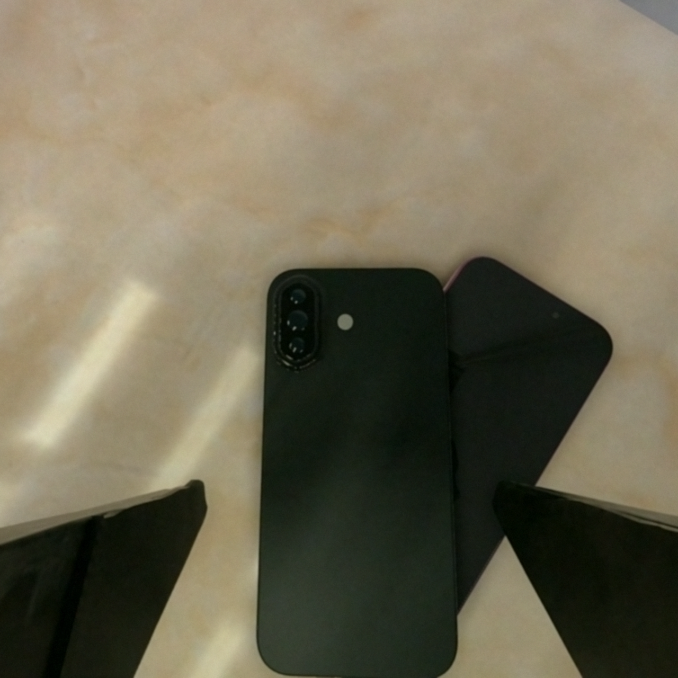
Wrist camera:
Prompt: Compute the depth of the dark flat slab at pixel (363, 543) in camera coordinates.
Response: 10.7 centimeters

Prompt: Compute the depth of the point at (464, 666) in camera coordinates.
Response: 12.2 centimeters

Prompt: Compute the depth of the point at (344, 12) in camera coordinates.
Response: 14.4 centimeters

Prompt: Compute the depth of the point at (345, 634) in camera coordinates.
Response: 10.4 centimeters

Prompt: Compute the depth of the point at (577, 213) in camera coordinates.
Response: 13.9 centimeters

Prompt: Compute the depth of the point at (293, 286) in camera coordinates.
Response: 11.6 centimeters

